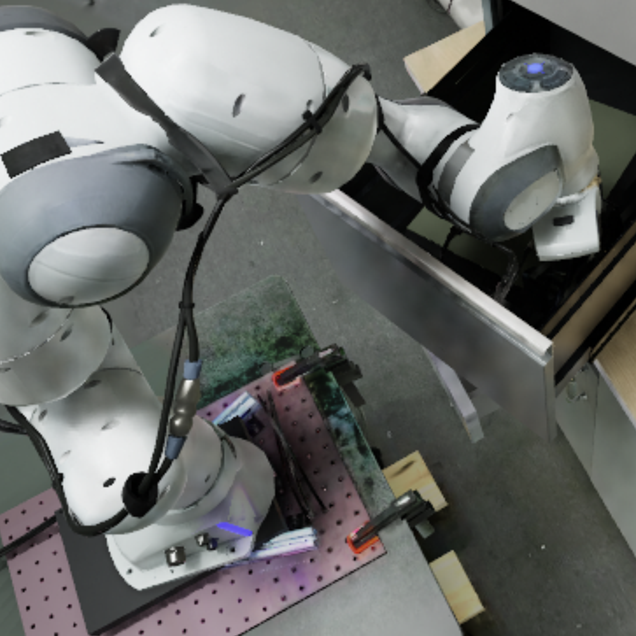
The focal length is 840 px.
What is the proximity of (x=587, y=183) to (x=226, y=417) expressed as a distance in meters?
0.610

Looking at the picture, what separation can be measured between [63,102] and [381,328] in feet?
5.640

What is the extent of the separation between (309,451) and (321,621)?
21.7cm

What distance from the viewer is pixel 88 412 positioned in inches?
30.40

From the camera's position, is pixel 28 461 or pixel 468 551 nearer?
pixel 28 461

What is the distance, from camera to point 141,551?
1.046m

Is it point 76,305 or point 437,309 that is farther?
point 437,309

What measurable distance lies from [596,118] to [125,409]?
2.379 ft

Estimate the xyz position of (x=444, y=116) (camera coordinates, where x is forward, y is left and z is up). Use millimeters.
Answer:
(801, -123, 196)

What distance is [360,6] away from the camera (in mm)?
2724

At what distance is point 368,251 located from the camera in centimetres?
96.4

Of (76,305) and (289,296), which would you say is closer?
(76,305)

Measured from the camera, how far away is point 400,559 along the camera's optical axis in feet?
3.529

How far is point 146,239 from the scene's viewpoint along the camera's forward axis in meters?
0.522

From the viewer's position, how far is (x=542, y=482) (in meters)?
1.925

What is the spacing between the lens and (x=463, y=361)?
1.035 metres

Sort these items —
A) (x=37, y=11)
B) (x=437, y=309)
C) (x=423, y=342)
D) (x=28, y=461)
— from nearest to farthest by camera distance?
(x=37, y=11) → (x=437, y=309) → (x=423, y=342) → (x=28, y=461)

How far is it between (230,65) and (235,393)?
0.745m

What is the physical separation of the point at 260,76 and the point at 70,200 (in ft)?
0.467

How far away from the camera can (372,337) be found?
2204 millimetres

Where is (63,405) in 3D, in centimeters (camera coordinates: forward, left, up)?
(78.0, 21.8, -7.6)

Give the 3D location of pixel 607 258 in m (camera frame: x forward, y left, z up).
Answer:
(0.873, -0.312, 0.064)

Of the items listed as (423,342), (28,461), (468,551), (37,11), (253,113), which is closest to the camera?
(253,113)
